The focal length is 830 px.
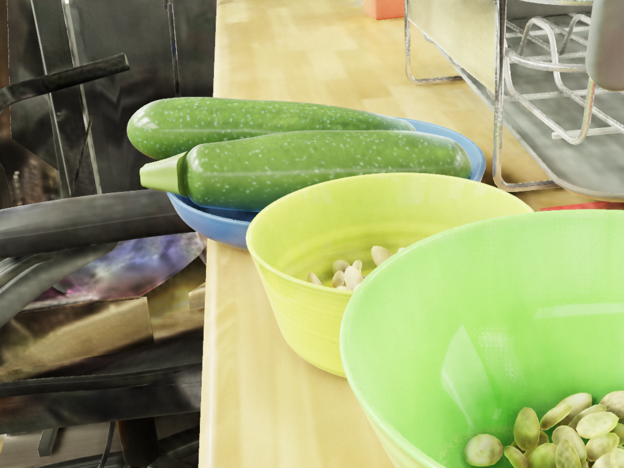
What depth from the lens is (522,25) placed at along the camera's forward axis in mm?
714

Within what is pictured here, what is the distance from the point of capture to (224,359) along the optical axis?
1.137ft

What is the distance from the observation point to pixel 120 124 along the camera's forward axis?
4.710 feet

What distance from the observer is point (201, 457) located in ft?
0.97

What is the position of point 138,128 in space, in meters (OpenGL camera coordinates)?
(-0.104, 0.063, -0.498)

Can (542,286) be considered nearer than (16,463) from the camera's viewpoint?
Yes

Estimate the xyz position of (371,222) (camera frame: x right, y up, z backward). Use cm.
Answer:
(2.8, 0.5, -39.7)

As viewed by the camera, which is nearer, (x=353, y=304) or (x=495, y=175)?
(x=353, y=304)

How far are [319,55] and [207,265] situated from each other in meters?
0.46

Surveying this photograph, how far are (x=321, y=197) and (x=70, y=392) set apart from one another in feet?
1.96

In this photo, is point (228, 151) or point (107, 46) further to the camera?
point (107, 46)

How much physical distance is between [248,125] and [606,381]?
27.4 cm

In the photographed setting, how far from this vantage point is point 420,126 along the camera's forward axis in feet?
1.79

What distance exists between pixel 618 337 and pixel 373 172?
18.7 centimetres

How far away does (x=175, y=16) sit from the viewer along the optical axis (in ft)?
4.49

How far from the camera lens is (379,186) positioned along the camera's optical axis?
0.40 meters

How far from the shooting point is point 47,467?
121.2 centimetres
